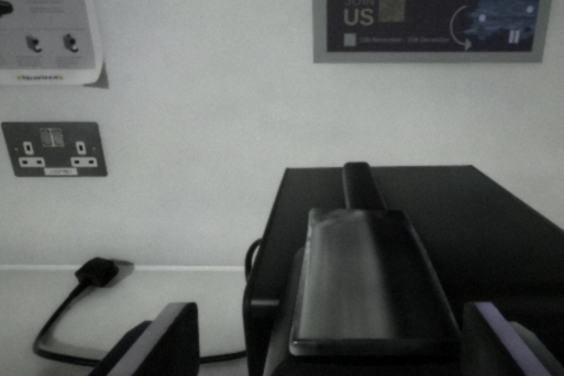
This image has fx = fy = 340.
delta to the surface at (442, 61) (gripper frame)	right 15.5 centimeters / up 11.7 centimeters / forward 40.2 centimeters
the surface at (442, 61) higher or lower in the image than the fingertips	higher
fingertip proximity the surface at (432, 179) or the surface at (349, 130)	the surface at (432, 179)
